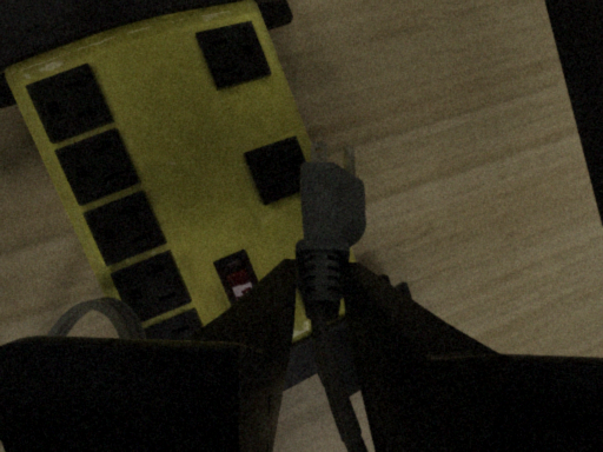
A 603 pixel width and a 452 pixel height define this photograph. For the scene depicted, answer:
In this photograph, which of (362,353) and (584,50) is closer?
(362,353)

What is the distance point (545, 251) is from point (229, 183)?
222 millimetres

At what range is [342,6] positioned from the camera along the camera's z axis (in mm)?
219

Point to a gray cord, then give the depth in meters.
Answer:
(318, 326), 0.100 meters

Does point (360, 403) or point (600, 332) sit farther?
point (600, 332)

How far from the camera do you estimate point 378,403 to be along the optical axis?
8.0 cm

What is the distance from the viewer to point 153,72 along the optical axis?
159 millimetres

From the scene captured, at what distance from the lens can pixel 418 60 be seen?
22.9cm

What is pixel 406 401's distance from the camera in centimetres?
6.6

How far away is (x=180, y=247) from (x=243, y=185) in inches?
1.57

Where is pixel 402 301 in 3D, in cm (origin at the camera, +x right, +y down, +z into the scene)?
(2.3, 1.7, 8.3)

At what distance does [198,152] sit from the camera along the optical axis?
0.535 feet

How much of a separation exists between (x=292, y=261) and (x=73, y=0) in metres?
0.146

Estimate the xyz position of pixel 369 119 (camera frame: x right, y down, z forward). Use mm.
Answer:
(42, -66, 223)

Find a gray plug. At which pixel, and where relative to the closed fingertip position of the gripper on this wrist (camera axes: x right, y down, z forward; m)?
[332,194], offset (0.006, -0.026, 0.003)

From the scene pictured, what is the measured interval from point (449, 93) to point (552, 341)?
7.31 inches

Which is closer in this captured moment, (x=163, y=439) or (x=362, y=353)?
(x=163, y=439)

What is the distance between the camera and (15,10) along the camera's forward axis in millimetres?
149

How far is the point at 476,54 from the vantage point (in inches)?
9.36
